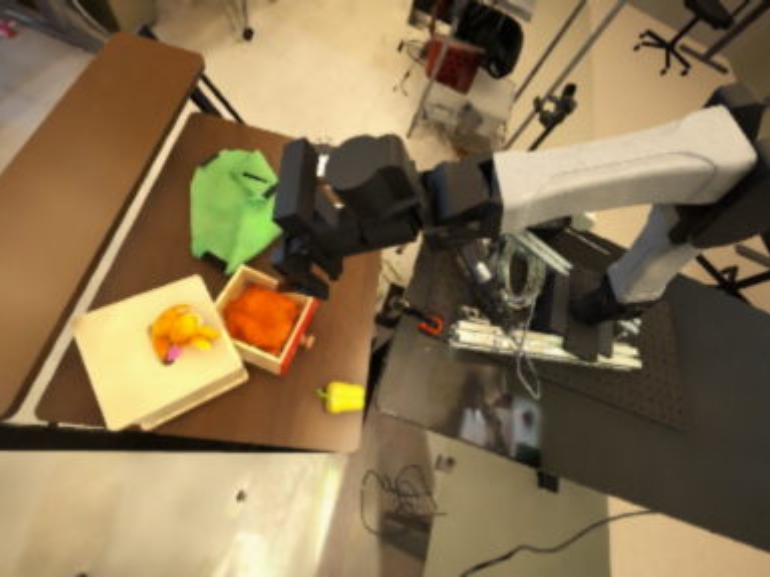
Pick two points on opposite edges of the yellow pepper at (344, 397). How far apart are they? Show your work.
True size ≈ 6.3 cm
Opposite edges: (323, 397), (362, 397)
Size in the image = 362 − 323 = 39 px
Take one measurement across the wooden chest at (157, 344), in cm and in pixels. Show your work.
True size ≈ 18.2 cm
Opposite edges: (139, 294), (182, 412)
Size in the image = √((182 − 139)² + (412 − 294)²) = 126 px
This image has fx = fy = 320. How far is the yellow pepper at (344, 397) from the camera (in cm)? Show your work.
Distance from the camera = focal length × true size / size in the image = 320 × 6.3 / 39 = 51.7 cm
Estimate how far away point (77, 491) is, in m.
0.930
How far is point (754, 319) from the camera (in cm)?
86.9
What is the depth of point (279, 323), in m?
0.497
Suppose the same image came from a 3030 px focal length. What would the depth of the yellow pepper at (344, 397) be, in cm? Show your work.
Distance from the camera = focal length × true size / size in the image = 3030 × 6.3 / 39 = 489.5 cm
